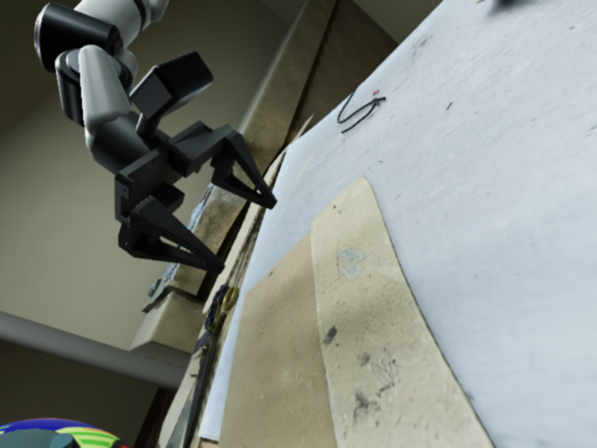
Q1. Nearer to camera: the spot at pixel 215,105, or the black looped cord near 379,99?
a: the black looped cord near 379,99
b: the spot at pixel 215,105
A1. a

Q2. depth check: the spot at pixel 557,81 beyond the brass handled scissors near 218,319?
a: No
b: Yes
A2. a

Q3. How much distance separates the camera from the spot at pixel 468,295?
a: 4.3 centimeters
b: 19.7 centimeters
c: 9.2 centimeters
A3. b

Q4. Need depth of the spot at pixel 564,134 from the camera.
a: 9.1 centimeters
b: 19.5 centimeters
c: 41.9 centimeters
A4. b

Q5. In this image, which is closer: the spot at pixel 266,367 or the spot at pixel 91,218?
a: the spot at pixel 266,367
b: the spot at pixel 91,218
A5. a

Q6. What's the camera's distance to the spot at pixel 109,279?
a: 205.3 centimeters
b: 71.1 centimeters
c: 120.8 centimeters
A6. c

